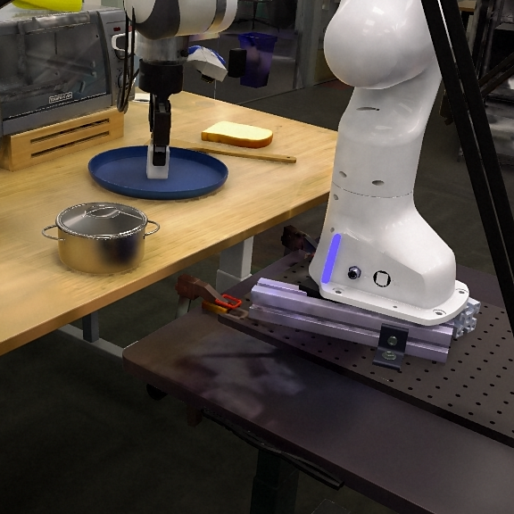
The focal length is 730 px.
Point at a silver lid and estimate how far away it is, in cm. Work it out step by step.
Position in the image: (78, 221)
Opposite edges: (55, 220), (148, 220)
Size in pixels = 148 - 55 = 93 px
True size ~ 12.0 cm
Depth = focal length * true size / size in pixels = 730 * 12.0 / 93 = 94.2 cm
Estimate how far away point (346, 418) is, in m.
0.851
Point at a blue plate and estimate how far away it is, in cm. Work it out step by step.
Position in the image: (187, 173)
Opposite edges: (88, 170), (227, 175)
Size in pixels = sqrt((227 - 88)**2 + (175 - 170)**2) = 139 px
True size ~ 24.5 cm
Depth = focal length * true size / size in pixels = 730 * 24.5 / 139 = 128.7 cm
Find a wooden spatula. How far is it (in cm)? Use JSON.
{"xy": [286, 159], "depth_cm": 141.1}
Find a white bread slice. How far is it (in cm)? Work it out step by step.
Position in the image: (236, 136)
Opposite edges: (205, 129), (272, 141)
Size in pixels = sqrt((272 - 205)**2 + (141 - 129)**2) = 68 px
True size ~ 14.1 cm
Depth = focal length * true size / size in pixels = 730 * 14.1 / 68 = 151.4 cm
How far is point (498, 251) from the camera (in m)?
0.578
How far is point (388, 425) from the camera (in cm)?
84.4
